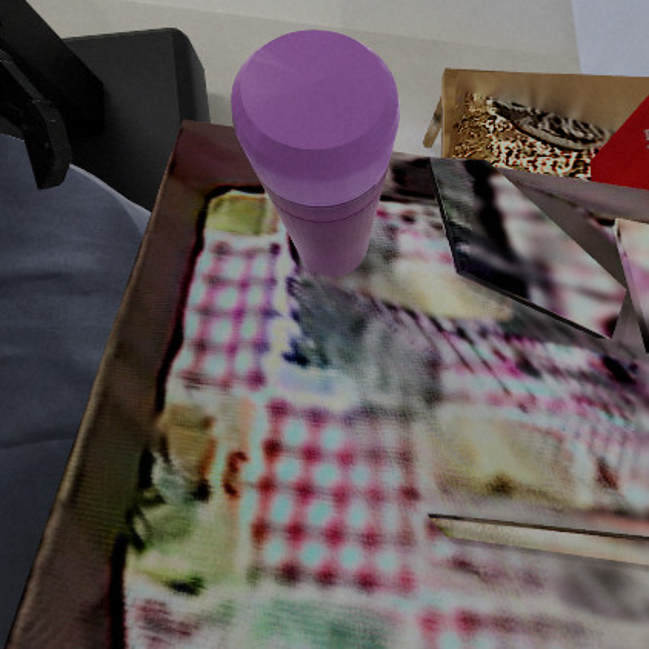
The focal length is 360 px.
From the surface at (x=512, y=282) to the surface at (x=86, y=43) it is 125.1 centimetres.
The distance from the camera to the surface at (x=145, y=123) comes out to 88.3 centimetres.
A string stretched from the surface at (x=532, y=262) to the surface at (x=331, y=111) would measure 26.4 centimetres.
For the surface at (x=331, y=111) versus the surface at (x=532, y=262), the deeper object is the surface at (x=532, y=262).
Of the surface at (x=371, y=56) and the surface at (x=86, y=43), the one sitting further away is the surface at (x=86, y=43).
The surface at (x=511, y=231) sits 29.3 centimetres from the camera.
